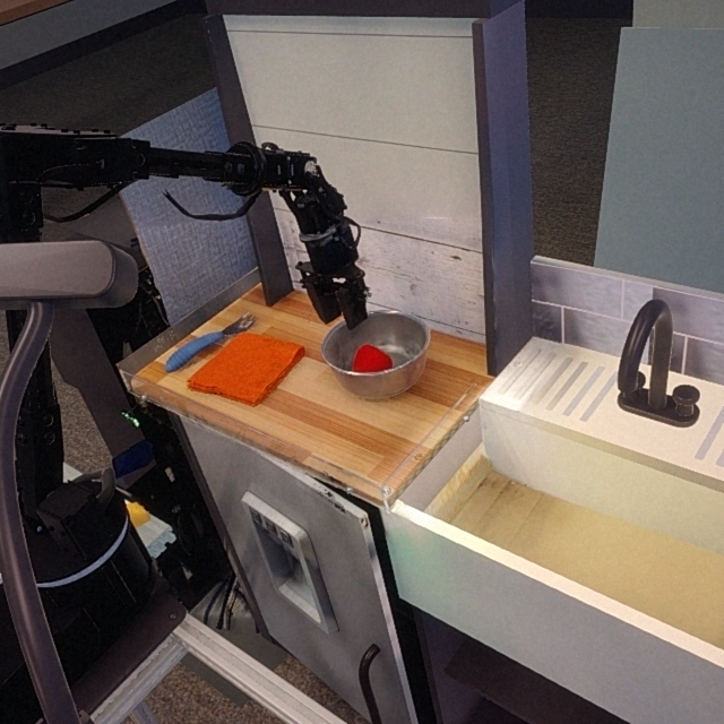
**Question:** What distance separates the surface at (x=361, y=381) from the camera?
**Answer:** 78.5 cm.

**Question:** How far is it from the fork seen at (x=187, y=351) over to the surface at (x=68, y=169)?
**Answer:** 44.7 cm.

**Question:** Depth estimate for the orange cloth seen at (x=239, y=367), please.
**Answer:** 88.6 cm.

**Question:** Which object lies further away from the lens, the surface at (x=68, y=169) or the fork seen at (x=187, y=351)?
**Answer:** The fork seen at (x=187, y=351).

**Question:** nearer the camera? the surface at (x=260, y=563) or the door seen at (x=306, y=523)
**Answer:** The door seen at (x=306, y=523).

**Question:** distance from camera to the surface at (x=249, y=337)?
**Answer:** 92.9 cm.

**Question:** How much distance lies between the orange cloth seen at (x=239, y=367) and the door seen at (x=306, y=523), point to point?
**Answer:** 20.0 cm.

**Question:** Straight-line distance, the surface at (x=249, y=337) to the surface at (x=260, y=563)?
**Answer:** 30.5 cm.

